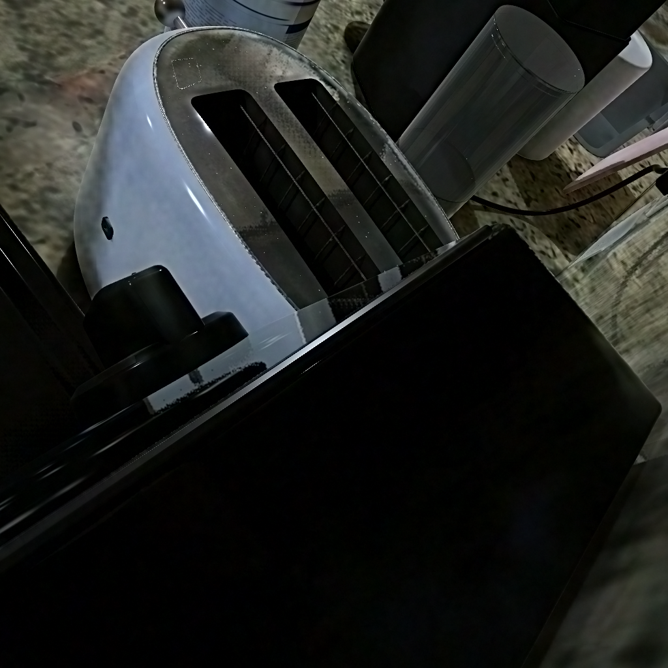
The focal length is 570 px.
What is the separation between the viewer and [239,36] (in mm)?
349

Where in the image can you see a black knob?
(132, 331)

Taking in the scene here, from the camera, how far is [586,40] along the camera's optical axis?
0.506 m

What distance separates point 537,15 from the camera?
493 millimetres

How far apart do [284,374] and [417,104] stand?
606 millimetres

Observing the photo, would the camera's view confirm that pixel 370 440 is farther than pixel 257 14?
No

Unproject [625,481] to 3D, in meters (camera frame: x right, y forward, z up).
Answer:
(0.066, 0.129, -0.033)

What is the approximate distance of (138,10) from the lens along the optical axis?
23.50 inches

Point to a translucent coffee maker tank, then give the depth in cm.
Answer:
(451, 134), 47.0 cm

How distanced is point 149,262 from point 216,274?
2.33 inches

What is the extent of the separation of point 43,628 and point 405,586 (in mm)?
47

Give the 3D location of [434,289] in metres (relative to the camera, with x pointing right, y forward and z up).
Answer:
(0.020, 0.115, 0.009)

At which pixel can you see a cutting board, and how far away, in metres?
[623, 158], 0.797 metres

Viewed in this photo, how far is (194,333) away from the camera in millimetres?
126

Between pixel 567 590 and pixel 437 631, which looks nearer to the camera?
pixel 437 631

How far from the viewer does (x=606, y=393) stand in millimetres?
125

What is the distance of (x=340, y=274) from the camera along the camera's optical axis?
1.085 ft

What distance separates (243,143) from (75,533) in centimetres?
31.2

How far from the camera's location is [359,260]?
1.024 feet

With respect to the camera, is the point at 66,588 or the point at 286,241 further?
the point at 286,241
